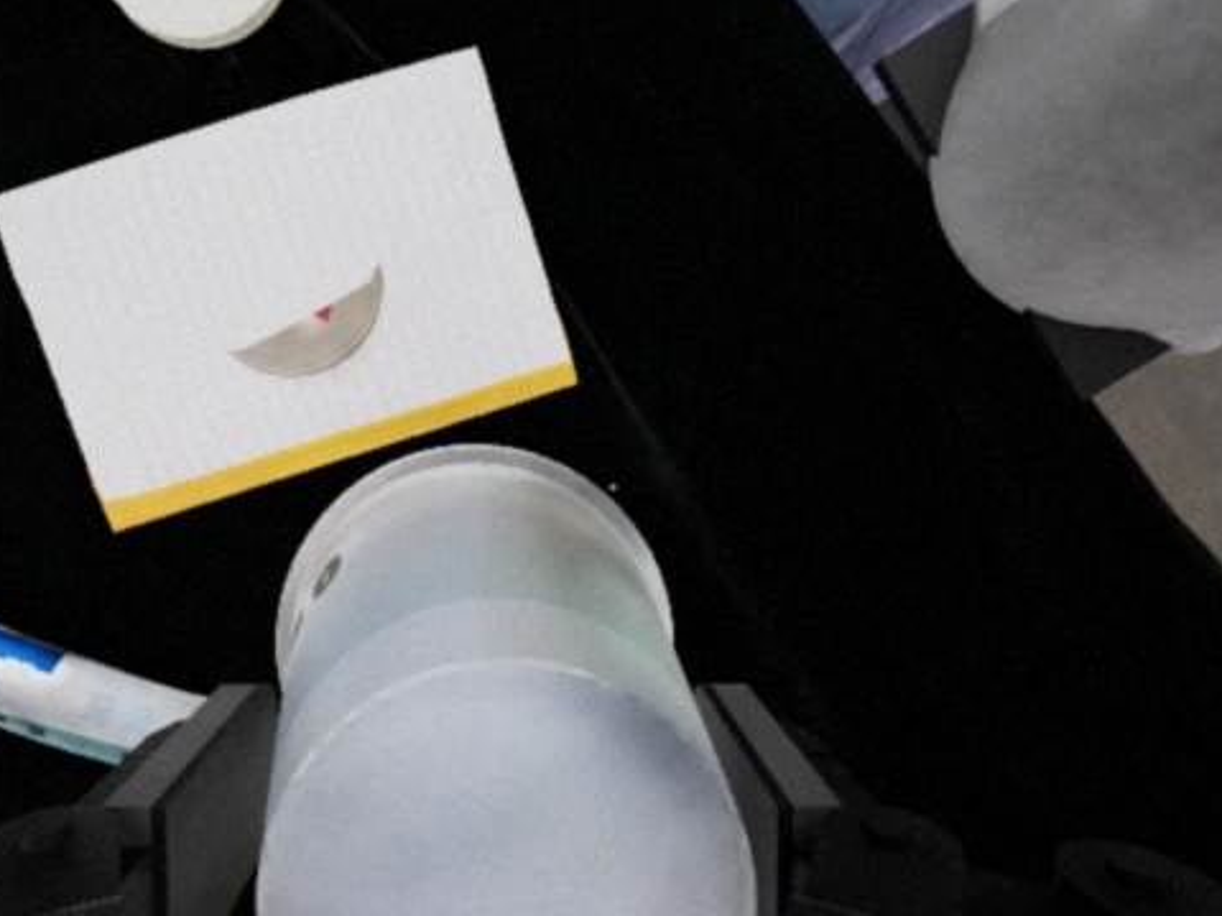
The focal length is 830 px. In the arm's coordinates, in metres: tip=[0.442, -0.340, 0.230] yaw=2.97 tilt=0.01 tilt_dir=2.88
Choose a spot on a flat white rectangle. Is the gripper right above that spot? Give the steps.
Flat white rectangle: pixel (248, 266)
Spot straight below the gripper: (499, 503)
Offset right in the image ≈ -0.103 m
Offset up in the image ≈ 0.101 m
Image right, in the arm's axes = (cos(yaw), sin(yaw)) = (cos(2.97), sin(2.97)) = (-0.985, 0.171)
Image up, in the arm's axes = (-sin(yaw), cos(yaw)) = (-0.171, -0.985)
Move = offset right × image right + offset up × image up = -0.103 × (-0.985, 0.171) + 0.101 × (-0.171, -0.985) = (0.084, -0.117) m
New position = tip + move = (0.442, -0.340) + (0.084, -0.117) = (0.526, -0.457) m
Distance to move = √(0.084² + (-0.117)²) = 0.144 m
Lined up (within 0.02 m)? 0.144 ≥ 0.02, so no
